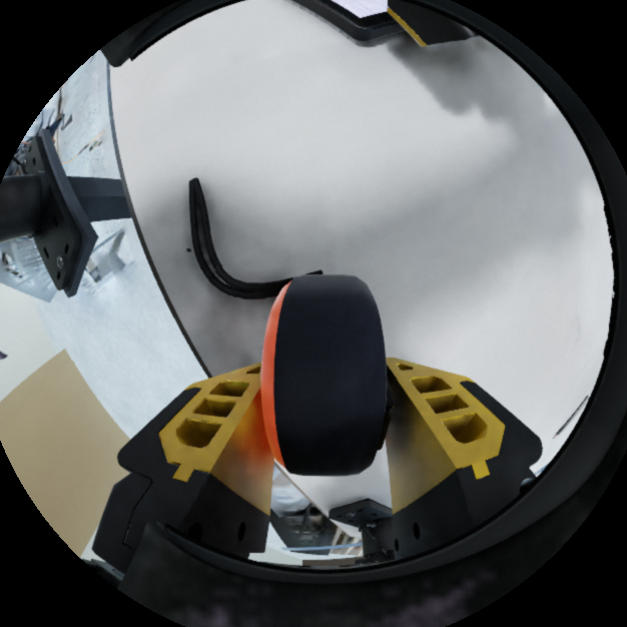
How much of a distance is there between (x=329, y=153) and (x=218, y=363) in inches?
6.30

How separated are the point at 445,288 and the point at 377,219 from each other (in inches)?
2.54

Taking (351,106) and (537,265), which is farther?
(537,265)

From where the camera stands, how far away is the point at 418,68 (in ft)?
0.266

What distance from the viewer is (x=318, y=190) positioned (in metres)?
0.120

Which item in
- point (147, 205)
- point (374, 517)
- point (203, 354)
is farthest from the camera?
point (374, 517)

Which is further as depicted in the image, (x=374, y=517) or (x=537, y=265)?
(x=374, y=517)

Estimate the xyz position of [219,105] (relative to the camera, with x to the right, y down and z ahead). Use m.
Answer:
(-0.059, -0.130, 0.097)

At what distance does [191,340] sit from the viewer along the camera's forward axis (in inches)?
6.23

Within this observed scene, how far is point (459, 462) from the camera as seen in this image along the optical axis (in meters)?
0.033

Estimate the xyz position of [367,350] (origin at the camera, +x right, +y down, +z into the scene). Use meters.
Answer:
(0.014, 0.009, 0.059)

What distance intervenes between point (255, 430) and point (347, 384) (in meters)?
0.032

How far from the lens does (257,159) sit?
113 millimetres

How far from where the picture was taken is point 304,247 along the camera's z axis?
0.434ft

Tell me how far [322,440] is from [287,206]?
4.61 inches

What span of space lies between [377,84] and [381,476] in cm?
35.8

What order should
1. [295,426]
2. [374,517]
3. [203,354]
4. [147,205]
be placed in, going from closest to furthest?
[295,426] → [147,205] → [203,354] → [374,517]

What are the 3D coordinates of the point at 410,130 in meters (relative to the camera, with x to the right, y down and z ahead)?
(0.058, -0.109, 0.102)

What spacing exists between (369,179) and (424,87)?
0.274 ft

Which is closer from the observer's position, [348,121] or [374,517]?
[348,121]

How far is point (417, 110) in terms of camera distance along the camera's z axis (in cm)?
9.6

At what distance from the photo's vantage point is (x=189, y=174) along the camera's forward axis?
0.378 ft

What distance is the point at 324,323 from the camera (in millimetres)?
64
